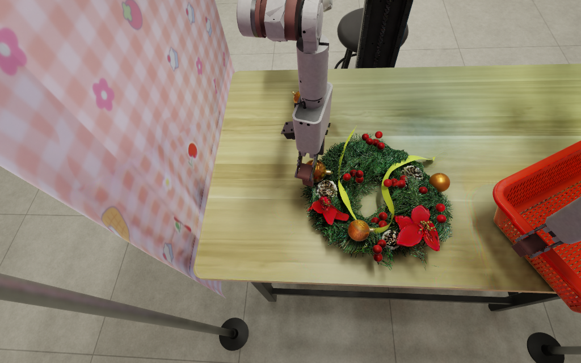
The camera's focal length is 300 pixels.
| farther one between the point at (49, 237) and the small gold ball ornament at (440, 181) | the point at (49, 237) |
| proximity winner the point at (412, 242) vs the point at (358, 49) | the point at (412, 242) |
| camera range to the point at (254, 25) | 341 mm |
